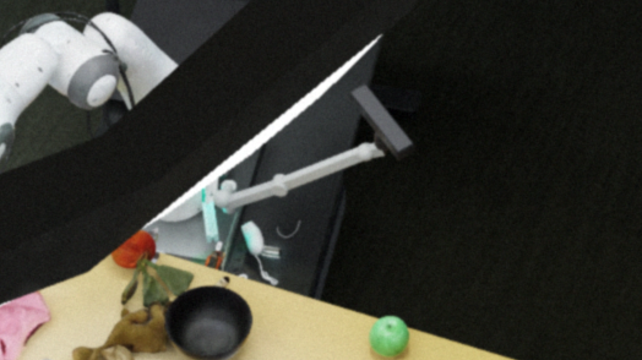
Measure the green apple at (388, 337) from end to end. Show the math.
Real size ≈ 8.1 cm
Edge pixels: (388, 316), (388, 357)
Size in pixels = 357 - 316 = 41 px
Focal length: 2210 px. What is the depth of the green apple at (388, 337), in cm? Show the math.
Depth = focal length · real size / size in pixels = 2210 · 8.1 / 41 = 436.6 cm
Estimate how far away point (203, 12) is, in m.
4.974
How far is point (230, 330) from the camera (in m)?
4.366
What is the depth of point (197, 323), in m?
4.374
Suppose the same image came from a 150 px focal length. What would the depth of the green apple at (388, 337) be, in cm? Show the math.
Depth = focal length · real size / size in pixels = 150 · 8.1 / 41 = 29.6 cm
